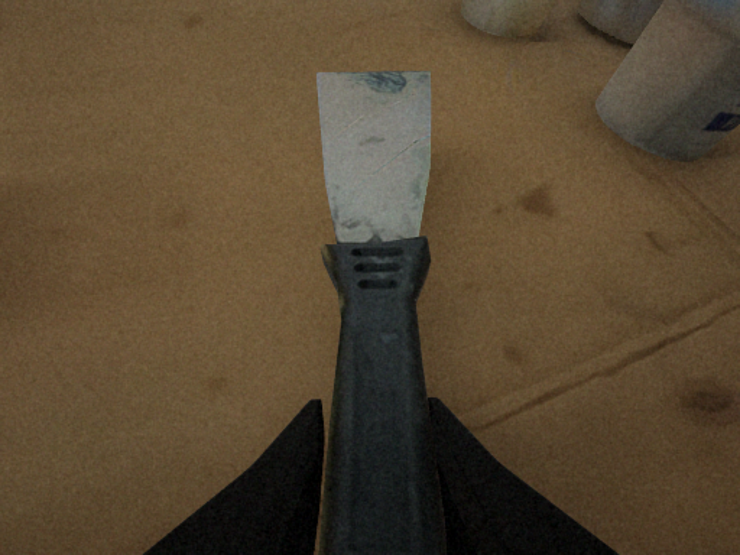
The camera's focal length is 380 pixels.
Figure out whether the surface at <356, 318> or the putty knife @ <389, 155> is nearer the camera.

The surface at <356, 318>.

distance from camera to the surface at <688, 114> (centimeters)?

Somewhere near 20.3 cm.

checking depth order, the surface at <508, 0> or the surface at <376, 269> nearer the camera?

The surface at <376, 269>.

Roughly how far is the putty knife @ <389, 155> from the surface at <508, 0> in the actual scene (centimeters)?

I get 21.1 cm.

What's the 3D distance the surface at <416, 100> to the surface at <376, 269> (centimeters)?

8.6 cm or so.

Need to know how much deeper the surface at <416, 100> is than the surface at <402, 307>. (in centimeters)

The surface at <416, 100> sits 5.3 cm further back.

